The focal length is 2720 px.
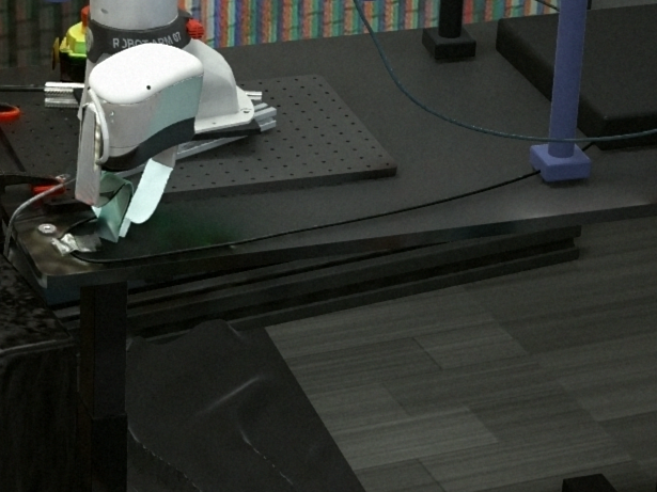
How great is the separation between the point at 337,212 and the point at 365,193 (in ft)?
0.223

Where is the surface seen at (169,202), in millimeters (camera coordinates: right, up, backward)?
(-195, 54, -3329)

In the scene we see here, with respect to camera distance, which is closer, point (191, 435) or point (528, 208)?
point (528, 208)

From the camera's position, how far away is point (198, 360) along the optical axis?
475.7cm

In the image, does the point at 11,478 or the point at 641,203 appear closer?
the point at 11,478

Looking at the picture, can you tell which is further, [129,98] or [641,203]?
[641,203]

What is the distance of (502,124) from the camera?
3.584 m

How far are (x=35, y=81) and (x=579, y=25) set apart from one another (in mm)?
761

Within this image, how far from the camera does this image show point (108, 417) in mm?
3570

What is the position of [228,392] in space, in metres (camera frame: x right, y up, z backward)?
(-0.172, -0.250, -4.655)

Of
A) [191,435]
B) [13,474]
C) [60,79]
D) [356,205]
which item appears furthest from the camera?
[191,435]

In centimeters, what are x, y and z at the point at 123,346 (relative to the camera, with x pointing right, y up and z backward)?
(-26.6, -13.0, -353.2)

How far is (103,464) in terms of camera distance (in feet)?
11.808

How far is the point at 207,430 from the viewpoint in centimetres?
450.3

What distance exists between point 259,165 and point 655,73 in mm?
587

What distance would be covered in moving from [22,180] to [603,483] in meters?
1.403

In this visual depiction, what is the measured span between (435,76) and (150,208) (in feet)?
1.998

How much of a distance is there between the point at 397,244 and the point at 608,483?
46.37 inches

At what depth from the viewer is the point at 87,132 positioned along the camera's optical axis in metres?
3.123

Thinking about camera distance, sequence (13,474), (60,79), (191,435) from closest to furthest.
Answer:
(13,474) < (60,79) < (191,435)

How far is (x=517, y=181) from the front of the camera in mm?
3428

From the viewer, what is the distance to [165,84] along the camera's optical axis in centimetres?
313.0

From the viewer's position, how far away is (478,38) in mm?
3844
